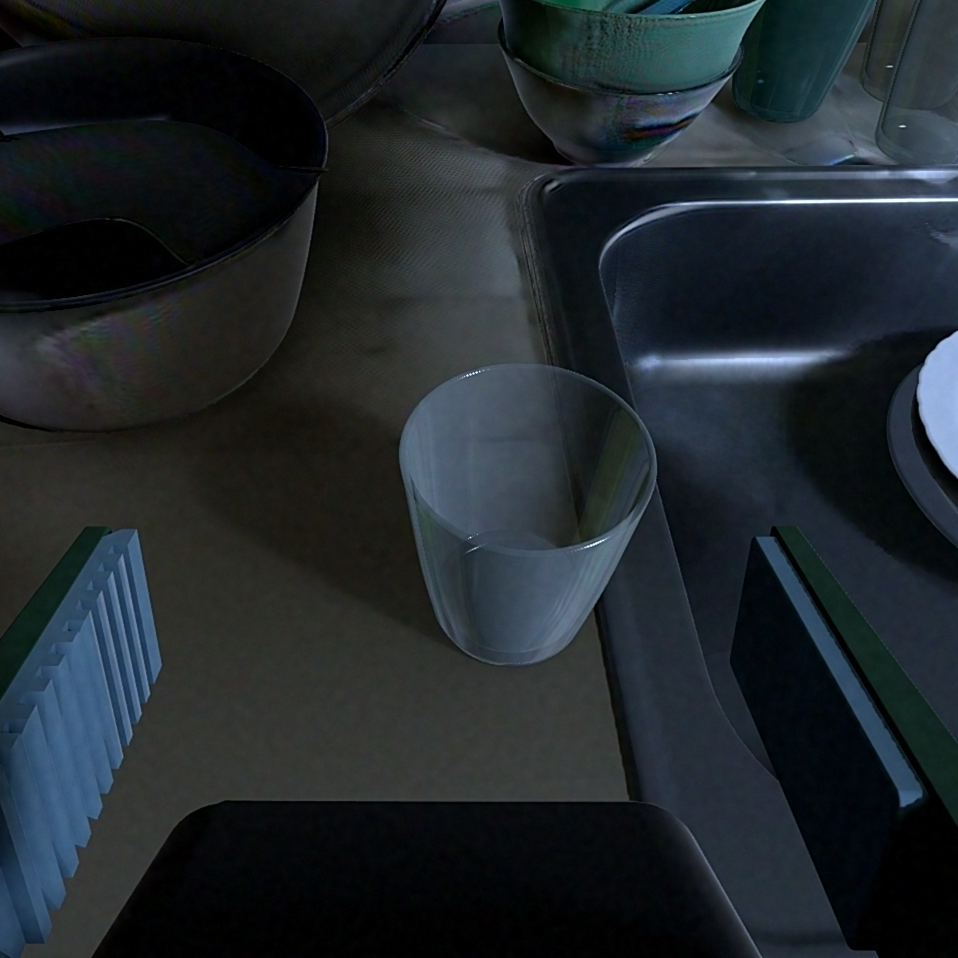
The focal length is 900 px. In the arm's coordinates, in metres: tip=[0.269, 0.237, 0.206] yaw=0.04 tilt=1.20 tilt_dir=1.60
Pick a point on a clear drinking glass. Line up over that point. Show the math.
Clear drinking glass: at (546, 460)
Going straight down, the gripper lands at: (431, 940)
Gap right in the picture: about 0.042 m
Gap up in the picture: about 0.150 m
Picture right, in the arm's axes = (cos(yaw), sin(yaw)) = (cos(0.04), sin(0.04)) = (0.999, 0.040)
Picture up, in the arm's axes = (-sin(yaw), cos(yaw)) = (-0.040, 0.999)
Move = gap right * picture right + gap up * picture up = 0.042 * (0.999, 0.040) + 0.150 * (-0.040, 0.999) = (0.036, 0.152) m
Target = tip + move = (0.269, 0.237) + (0.036, 0.152) = (0.305, 0.389) m
Length of the move = sqrt(0.036^2 + 0.152^2) = 0.156 m
Lined up already (within 0.02 m)? 0.156 >= 0.02, so no
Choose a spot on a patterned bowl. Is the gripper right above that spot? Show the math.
Patterned bowl: at (626, 142)
Going straight down, the gripper lands at: (431, 940)
Gap right in the picture: about 0.109 m
Gap up in the picture: about 0.406 m
Picture right, in the arm's axes = (cos(yaw), sin(yaw)) = (cos(0.04), sin(0.04)) = (0.999, 0.040)
Picture up, in the arm's axes = (-sin(yaw), cos(yaw)) = (-0.040, 0.999)
Move = gap right * picture right + gap up * picture up = 0.109 * (0.999, 0.040) + 0.406 * (-0.040, 0.999) = (0.093, 0.410) m
Target = tip + move = (0.269, 0.237) + (0.093, 0.410) = (0.362, 0.647) m
Length of the move = sqrt(0.093^2 + 0.410^2) = 0.420 m
Lined up (within 0.02 m)? 0.420 >= 0.02, so no
